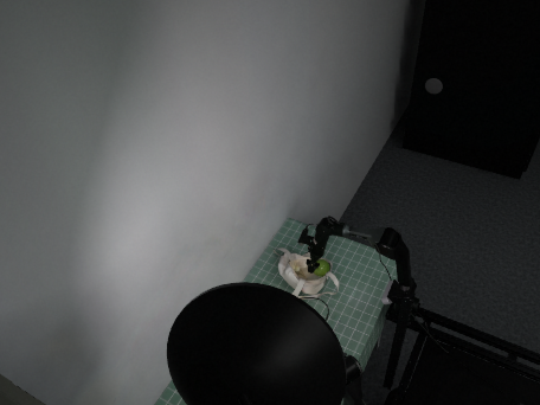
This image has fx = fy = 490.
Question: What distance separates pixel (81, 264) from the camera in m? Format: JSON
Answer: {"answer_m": 1.3}

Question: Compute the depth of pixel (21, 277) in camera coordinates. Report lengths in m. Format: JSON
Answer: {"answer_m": 1.1}

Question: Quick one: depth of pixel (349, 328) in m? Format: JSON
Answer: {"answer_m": 2.0}

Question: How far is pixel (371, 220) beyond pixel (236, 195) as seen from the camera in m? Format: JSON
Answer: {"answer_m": 1.5}

